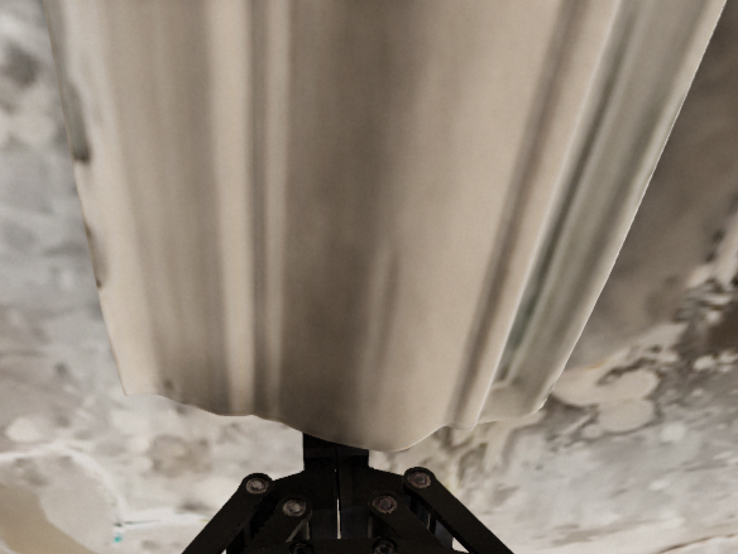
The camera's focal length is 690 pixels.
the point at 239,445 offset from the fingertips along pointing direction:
0.01 m.
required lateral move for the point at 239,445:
Left.
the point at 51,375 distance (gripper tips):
0.07 m.
